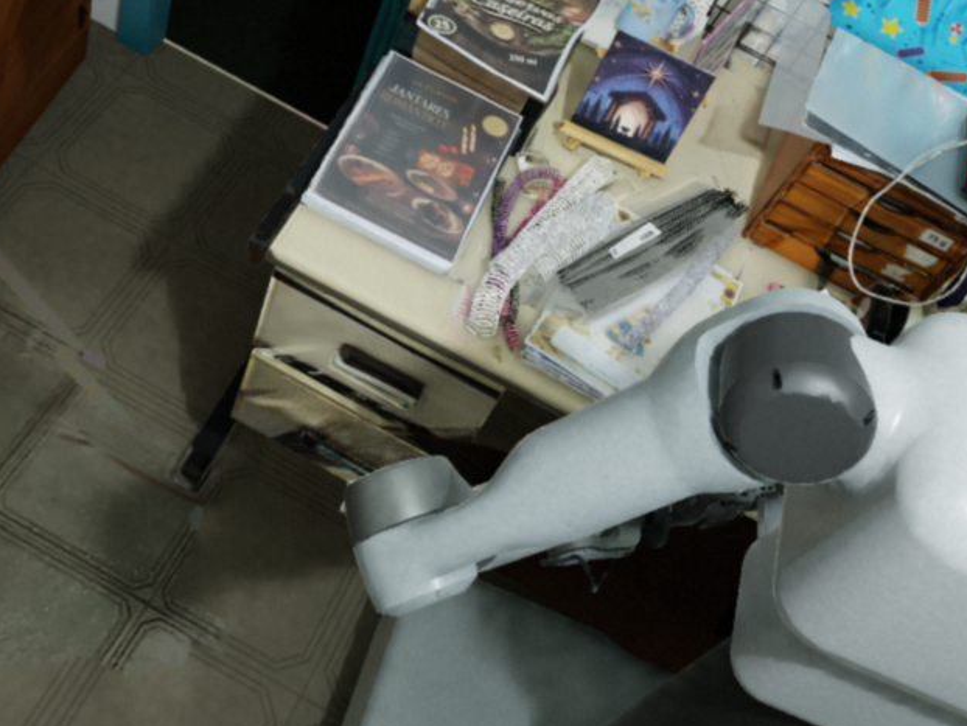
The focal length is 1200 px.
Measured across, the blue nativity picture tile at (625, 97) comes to 0.15 m.
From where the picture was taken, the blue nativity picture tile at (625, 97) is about 1.70 m away.
